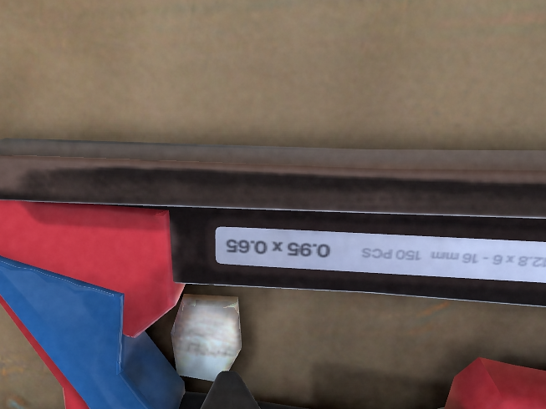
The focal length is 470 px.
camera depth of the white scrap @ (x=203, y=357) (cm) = 12.7
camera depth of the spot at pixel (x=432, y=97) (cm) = 11.0
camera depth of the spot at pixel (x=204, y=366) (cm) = 12.8
